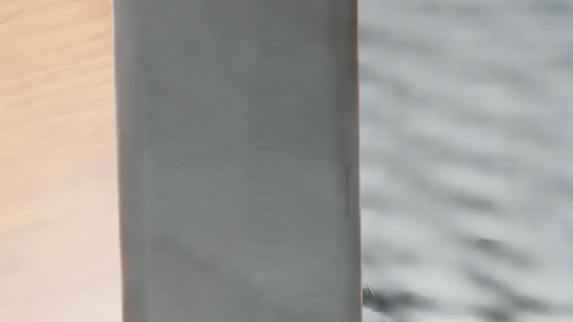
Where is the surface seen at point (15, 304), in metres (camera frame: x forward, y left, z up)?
(0.375, 0.084, -0.044)

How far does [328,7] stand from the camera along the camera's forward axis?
0.325ft

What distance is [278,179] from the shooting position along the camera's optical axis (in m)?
0.100

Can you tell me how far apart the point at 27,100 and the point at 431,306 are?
0.137m

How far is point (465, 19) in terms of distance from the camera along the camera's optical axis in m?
0.359

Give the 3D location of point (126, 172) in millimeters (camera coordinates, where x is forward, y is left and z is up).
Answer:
(99, 13, -1)

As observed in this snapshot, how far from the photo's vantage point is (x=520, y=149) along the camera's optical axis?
14.27 inches

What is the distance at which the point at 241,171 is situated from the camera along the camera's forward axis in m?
0.099

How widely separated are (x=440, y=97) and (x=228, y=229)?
0.265m

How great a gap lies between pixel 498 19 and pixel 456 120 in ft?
0.104

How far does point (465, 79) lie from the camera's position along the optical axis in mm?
360

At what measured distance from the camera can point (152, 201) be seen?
9.9 centimetres

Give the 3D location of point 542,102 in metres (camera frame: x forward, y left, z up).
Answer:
(0.362, -0.075, 0.017)

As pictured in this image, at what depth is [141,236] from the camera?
9.9cm

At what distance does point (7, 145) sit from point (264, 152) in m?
0.286

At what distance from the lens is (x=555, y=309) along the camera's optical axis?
36.6 centimetres
